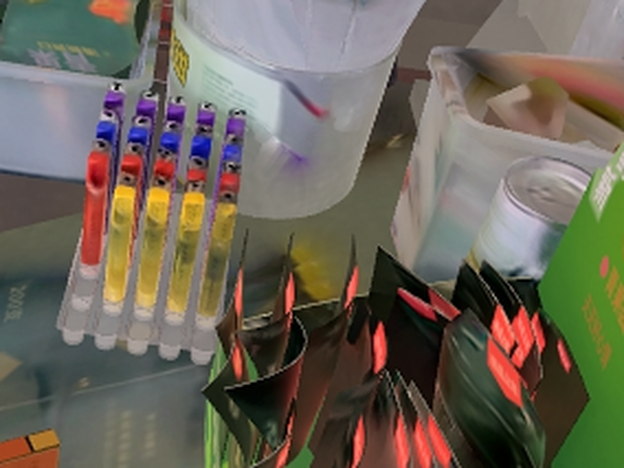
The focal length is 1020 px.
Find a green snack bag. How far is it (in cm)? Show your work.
Position in the image: (47, 34)
Edge pixels: (4, 16), (135, 35)
Apparent span = sqrt((135 - 4)^2 + (35 - 16)^2) = 132 px
True span: about 7.2 cm
Distance = focal length * true span / apparent span = 1020 * 7.2 / 132 = 55.6 cm
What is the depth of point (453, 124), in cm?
52.3
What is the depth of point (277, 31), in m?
0.539
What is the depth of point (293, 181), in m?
0.611
